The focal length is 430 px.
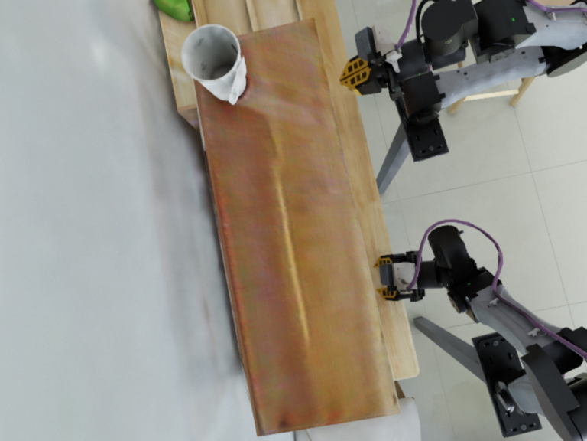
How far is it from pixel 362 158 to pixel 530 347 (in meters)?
0.56

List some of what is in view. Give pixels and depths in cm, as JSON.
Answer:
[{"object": "stool", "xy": [455, 105], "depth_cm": 192.5}, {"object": "wooden display cabinet", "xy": [276, 185], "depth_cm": 61.8}]

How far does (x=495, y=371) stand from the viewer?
3.007ft

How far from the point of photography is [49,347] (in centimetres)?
38.8

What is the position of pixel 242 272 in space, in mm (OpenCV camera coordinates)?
(-72, 73, 610)

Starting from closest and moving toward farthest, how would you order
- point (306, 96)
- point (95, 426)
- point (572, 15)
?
point (95, 426) < point (306, 96) < point (572, 15)

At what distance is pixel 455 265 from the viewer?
31.03 inches

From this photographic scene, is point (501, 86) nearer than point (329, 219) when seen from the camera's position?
No

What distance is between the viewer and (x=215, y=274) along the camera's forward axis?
95.1 centimetres

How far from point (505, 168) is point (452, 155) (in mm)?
243

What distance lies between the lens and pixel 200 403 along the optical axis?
0.71 meters

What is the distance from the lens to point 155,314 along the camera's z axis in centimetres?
61.6

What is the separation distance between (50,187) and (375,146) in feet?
5.71

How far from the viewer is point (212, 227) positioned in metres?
1.01

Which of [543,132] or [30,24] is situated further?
[543,132]

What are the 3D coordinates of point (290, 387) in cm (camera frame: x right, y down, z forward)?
(-0.4, 22.6, 58.7)

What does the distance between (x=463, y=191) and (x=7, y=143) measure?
6.187 feet

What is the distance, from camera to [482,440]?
1.85 m
